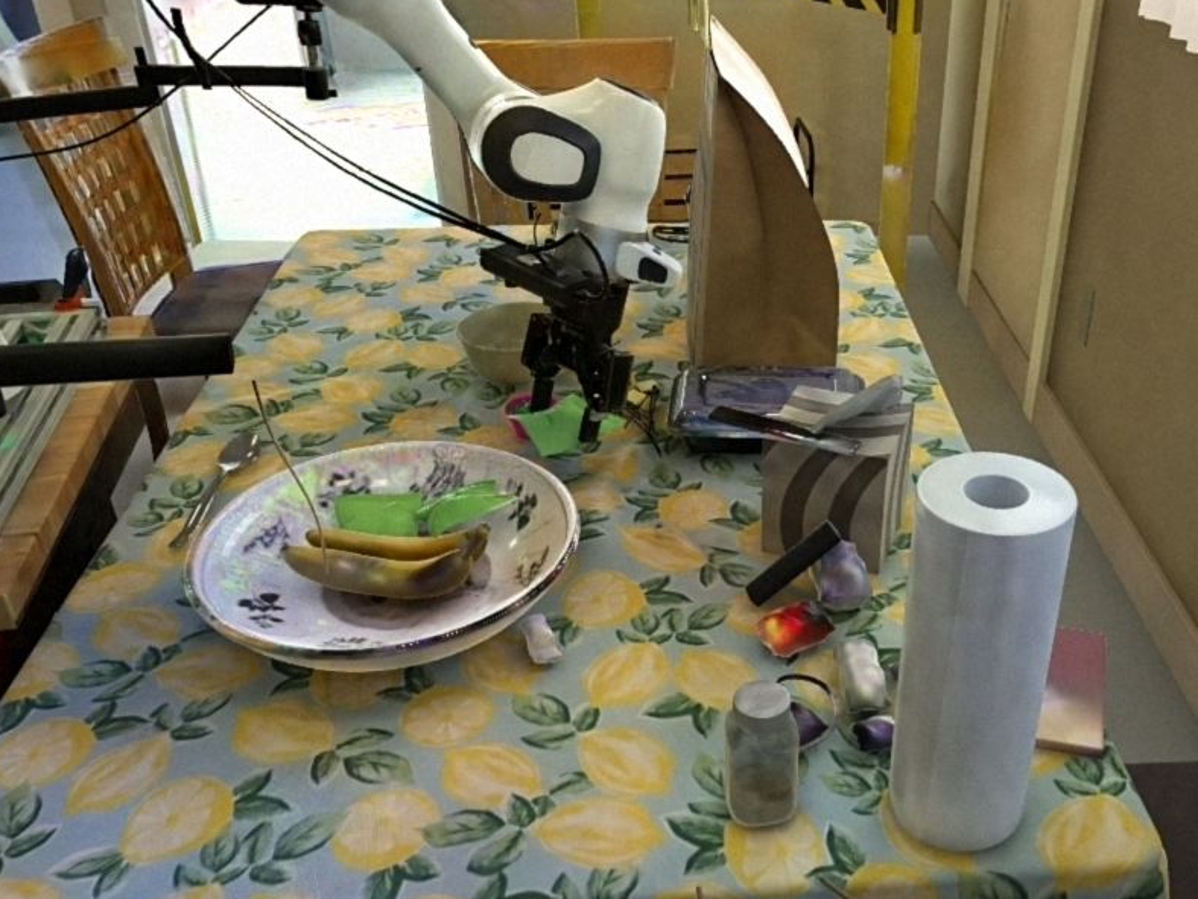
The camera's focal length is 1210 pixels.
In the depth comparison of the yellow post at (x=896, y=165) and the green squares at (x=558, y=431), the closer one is the green squares.
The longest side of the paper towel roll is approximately 0.29m.
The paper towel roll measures 0.10m across.
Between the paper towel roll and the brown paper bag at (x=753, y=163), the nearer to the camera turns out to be the paper towel roll.
